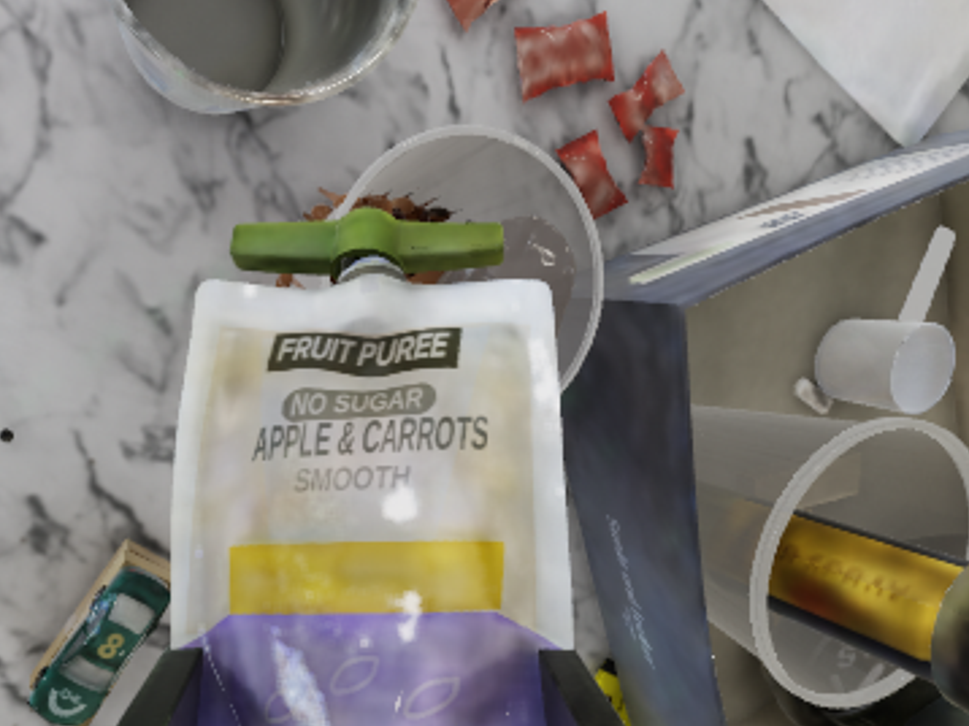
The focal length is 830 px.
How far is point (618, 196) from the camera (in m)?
0.40
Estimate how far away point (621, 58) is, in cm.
39.3
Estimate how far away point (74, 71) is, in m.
0.32
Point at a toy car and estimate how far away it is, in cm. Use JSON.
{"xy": [142, 608], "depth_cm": 33.3}
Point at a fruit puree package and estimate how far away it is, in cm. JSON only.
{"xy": [447, 545], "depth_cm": 14.0}
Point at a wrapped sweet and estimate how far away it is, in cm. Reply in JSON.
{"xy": [586, 150], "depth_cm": 39.0}
